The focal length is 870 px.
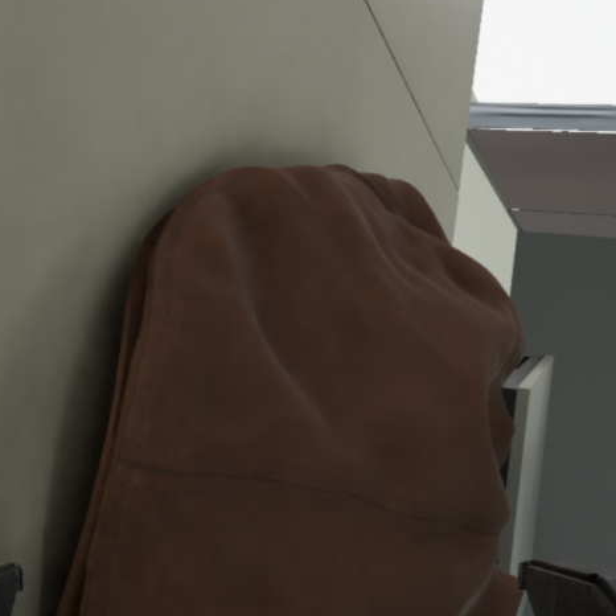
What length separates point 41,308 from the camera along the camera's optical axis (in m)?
0.158

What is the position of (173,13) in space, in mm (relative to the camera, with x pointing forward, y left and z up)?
(195, 30, 67)

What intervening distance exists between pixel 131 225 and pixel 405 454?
8.3 centimetres

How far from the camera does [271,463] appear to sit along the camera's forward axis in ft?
0.587

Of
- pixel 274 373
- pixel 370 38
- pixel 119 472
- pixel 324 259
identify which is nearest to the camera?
pixel 119 472

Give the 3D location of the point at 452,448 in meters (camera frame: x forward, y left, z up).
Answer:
(0.215, -0.035, -0.034)

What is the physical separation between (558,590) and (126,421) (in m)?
0.079

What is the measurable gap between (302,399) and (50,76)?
85mm

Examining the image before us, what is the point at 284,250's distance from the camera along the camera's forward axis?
0.214 metres

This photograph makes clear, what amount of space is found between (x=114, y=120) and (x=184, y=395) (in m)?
0.058

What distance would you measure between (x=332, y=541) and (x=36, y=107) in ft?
0.358

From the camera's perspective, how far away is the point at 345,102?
0.332m

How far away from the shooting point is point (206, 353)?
6.85 inches

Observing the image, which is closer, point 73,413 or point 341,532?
point 73,413

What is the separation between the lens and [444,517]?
21.7 cm

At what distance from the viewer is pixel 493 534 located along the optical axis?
0.816ft

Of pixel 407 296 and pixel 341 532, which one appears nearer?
pixel 341 532

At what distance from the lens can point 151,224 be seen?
19.5 centimetres

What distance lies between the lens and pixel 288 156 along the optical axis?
278mm

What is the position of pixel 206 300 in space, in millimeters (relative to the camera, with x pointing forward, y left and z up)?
(178, 21, 1)

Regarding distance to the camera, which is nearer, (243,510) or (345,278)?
(243,510)

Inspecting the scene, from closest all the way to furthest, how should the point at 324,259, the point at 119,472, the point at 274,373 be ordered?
the point at 119,472, the point at 274,373, the point at 324,259

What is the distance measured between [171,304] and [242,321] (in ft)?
0.059
